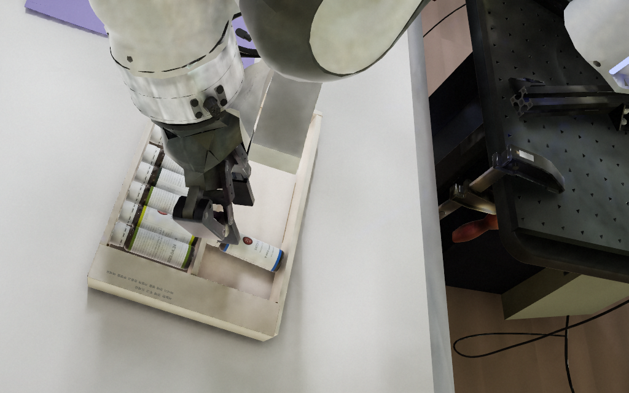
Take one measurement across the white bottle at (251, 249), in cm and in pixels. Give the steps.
Actual size ≈ 2.4 cm
Endpoints: (247, 261), (256, 239)
Size in the image = √((256 - 247)² + (261 - 239)²) = 24 px
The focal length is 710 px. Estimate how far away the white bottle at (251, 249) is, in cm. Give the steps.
Depth = focal length · actual size / size in the image = 710 · 2.4 / 24 = 71.0 cm
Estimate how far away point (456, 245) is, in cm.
154.2
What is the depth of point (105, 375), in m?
0.622
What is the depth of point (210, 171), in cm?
58.0
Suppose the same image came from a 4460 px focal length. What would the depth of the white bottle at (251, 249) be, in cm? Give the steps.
Depth = focal length · actual size / size in the image = 4460 · 2.4 / 24 = 446.0 cm
